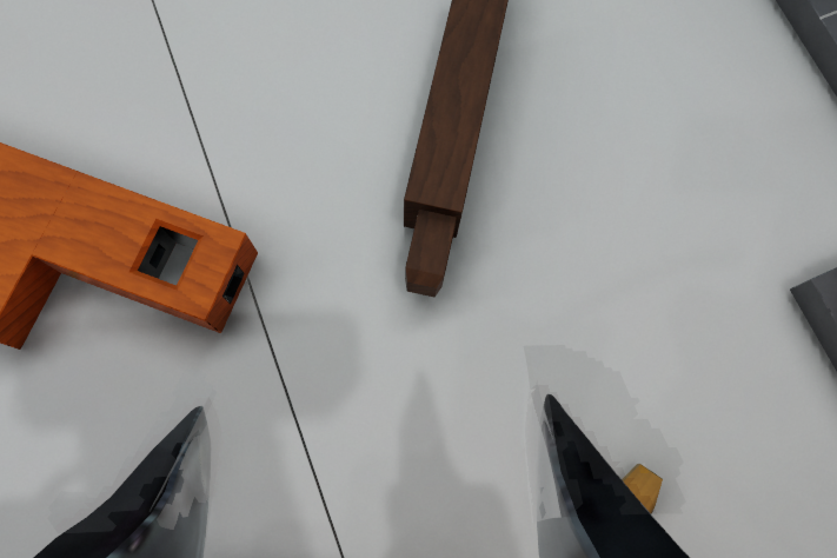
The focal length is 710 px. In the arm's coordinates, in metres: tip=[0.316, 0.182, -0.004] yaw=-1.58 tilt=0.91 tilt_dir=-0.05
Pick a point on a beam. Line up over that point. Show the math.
Beam: at (15, 274)
Where the gripper would land: (383, 444)
Gap right in the picture ≈ -0.088 m
Gap up in the picture ≈ 0.041 m
Picture right, in the arm's axes = (cos(yaw), sin(yaw)) = (cos(-1.58), sin(-1.58)) = (-0.009, -1.000)
Picture up, in the arm's axes = (-sin(yaw), cos(yaw)) = (1.000, -0.009)
Move = gap right · picture right + gap up · picture up = -0.088 · (-0.009, -1.000) + 0.041 · (1.000, -0.009) = (0.042, 0.088) m
Goal = tip + move = (0.316, 0.182) + (0.042, 0.088) = (0.358, 0.270) m
Length of the move = √(0.042² + 0.088²) = 0.098 m
Already lined up (within 0.02 m)? 0.098 ≥ 0.02, so no
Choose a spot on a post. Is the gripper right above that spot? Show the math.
Post: at (464, 68)
Where the gripper would land: (383, 444)
Gap right in the picture ≈ 0.022 m
Gap up in the picture ≈ 0.095 m
Picture right, in the arm's axes = (cos(yaw), sin(yaw)) = (cos(-1.58), sin(-1.58)) = (-0.009, -1.000)
Picture up, in the arm's axes = (-sin(yaw), cos(yaw)) = (1.000, -0.009)
Move = gap right · picture right + gap up · picture up = 0.022 · (-0.009, -1.000) + 0.095 · (1.000, -0.009) = (0.095, -0.023) m
Goal = tip + move = (0.316, 0.182) + (0.095, -0.023) = (0.411, 0.159) m
Length of the move = √(0.095² + (-0.023)²) = 0.098 m
Lined up (within 0.02 m)? 0.098 ≥ 0.02, so no
